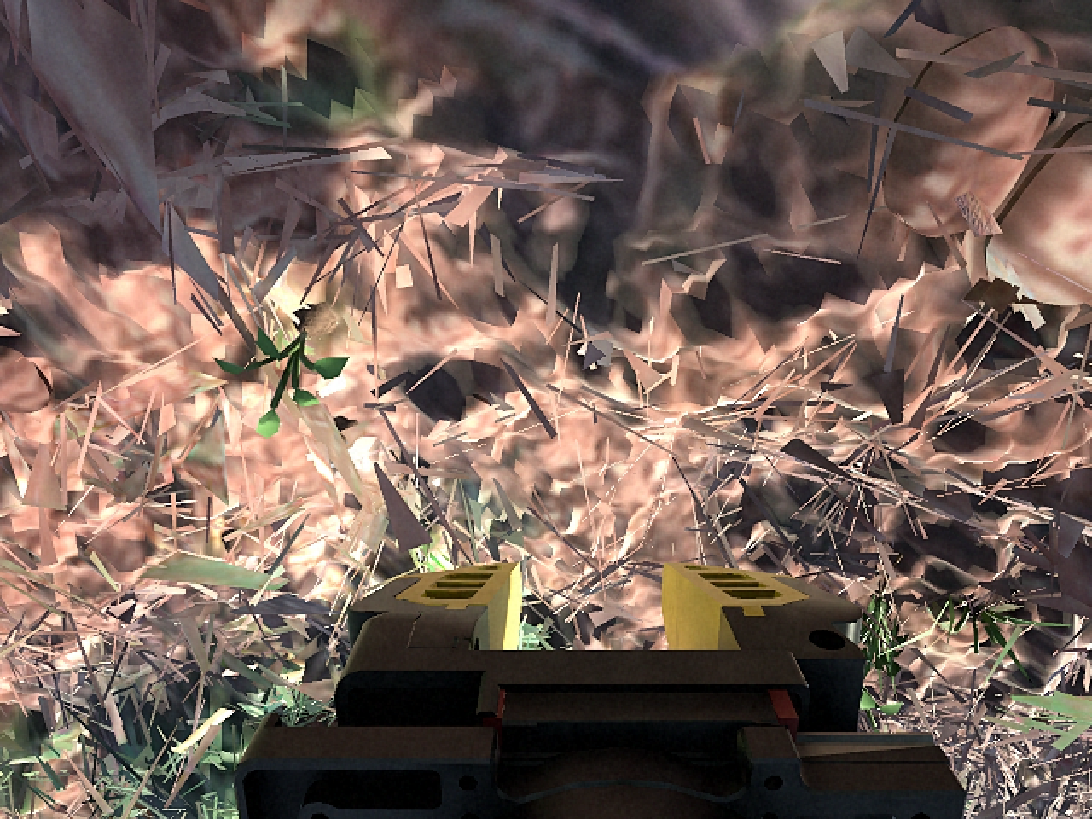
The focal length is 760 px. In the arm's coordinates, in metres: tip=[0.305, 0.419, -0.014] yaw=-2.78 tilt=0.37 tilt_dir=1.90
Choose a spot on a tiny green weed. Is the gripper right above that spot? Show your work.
Tiny green weed: at (326, 367)
Going straight down, the gripper lands at: (587, 413)
Offset right in the picture ≈ -0.070 m
Offset up in the picture ≈ 0.047 m
Picture right, in the arm's axes = (cos(yaw), sin(yaw)) = (cos(-2.78), sin(-2.78)) = (-0.935, -0.354)
Picture up, in the arm's axes = (-sin(yaw), cos(yaw)) = (0.354, -0.935)
Move = offset right × picture right + offset up × picture up = -0.070 × (-0.935, -0.354) + 0.047 × (0.354, -0.935) = (0.082, -0.019) m
New position = tip + move = (0.305, 0.419) + (0.082, -0.019) = (0.387, 0.400) m
Length of the move = √(0.082² + (-0.019)²) = 0.084 m
Lined up (within 0.02 m)? 0.084 ≥ 0.02, so no
